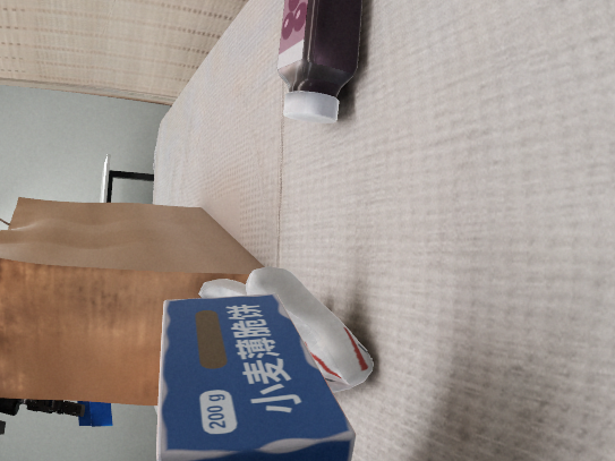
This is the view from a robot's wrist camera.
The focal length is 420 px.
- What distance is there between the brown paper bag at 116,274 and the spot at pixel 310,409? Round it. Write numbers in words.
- twenty-eight centimetres
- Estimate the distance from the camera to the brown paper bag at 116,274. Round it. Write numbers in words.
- thirty-three centimetres
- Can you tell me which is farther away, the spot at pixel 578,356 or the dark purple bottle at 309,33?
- the dark purple bottle at 309,33
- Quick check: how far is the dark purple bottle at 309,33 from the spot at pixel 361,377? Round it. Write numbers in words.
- twenty-four centimetres
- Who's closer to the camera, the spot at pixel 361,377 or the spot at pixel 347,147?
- the spot at pixel 361,377
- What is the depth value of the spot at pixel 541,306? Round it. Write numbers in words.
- seventeen centimetres
